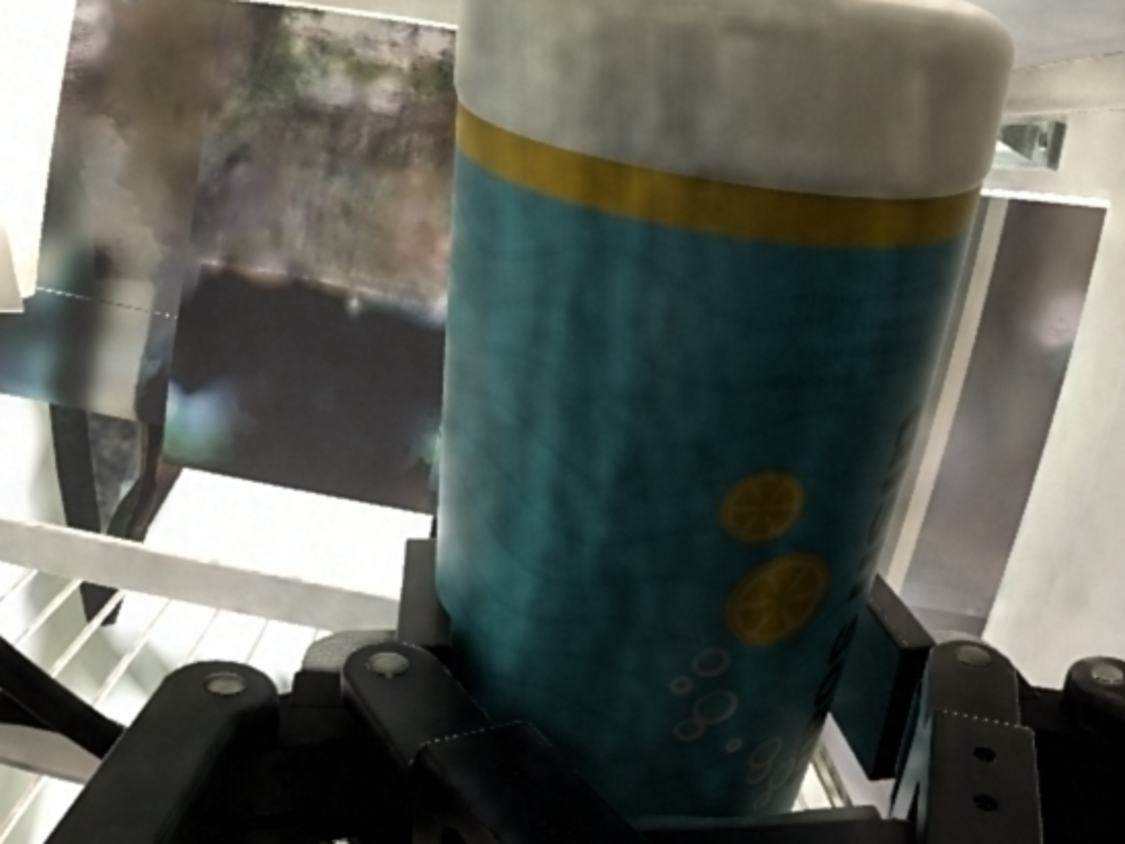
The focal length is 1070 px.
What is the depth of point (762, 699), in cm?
12.5
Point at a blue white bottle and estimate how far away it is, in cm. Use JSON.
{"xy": [781, 136], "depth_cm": 8.6}
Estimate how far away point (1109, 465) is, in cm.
28.4
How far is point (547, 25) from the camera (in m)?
0.090
